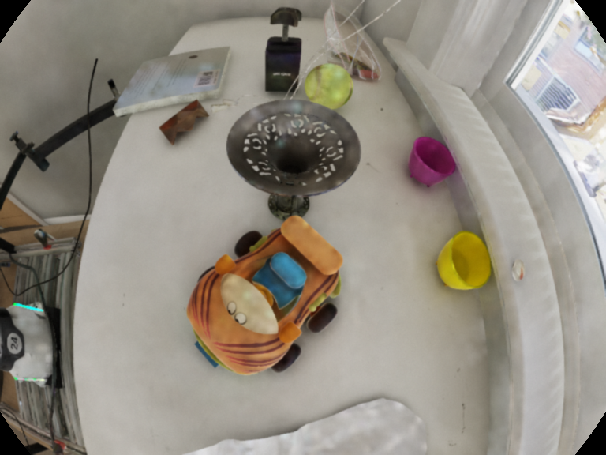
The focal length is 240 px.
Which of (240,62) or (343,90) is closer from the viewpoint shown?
(343,90)

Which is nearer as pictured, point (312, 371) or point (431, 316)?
point (312, 371)

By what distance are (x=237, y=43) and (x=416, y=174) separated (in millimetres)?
427

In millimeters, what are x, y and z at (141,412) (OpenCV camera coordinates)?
(-145, 166, 140)

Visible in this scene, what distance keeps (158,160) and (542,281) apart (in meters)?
0.434

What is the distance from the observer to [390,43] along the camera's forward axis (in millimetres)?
302

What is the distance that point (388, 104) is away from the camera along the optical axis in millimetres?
330

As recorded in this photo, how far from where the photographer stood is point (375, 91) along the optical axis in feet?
1.123

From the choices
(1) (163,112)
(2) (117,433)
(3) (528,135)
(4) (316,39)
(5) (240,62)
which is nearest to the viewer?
(2) (117,433)

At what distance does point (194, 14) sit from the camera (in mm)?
428

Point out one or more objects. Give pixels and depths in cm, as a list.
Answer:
- orange toy car (286, 268): 15.5 cm
- light blue book (176, 72): 30.8 cm
- tennis ball (338, 89): 25.9 cm
- window sill (485, 167): 19.6 cm
- black clamp (278, 80): 29.2 cm
- yellow cup (461, 257): 22.8 cm

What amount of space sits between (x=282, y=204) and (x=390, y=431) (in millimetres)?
233

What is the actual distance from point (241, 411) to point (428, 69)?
45.9 centimetres

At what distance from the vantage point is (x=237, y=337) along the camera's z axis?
0.435 feet

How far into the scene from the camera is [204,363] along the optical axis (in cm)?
17.1

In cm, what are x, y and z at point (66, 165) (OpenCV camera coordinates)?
(-118.7, -31.1, 78.8)

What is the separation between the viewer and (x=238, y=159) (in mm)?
152

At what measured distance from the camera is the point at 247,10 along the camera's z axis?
1.477 feet
